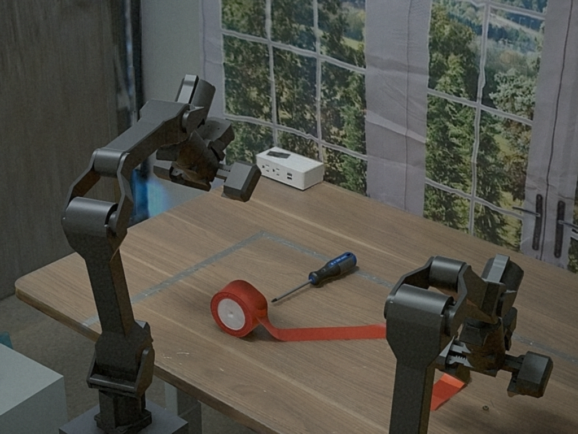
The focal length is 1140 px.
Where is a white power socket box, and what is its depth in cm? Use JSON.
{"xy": [287, 172], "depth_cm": 249.0}
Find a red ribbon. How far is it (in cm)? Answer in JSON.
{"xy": [249, 310], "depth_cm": 192.5}
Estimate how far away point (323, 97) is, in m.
2.439
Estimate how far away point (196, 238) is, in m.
2.288
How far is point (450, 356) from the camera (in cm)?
170.4
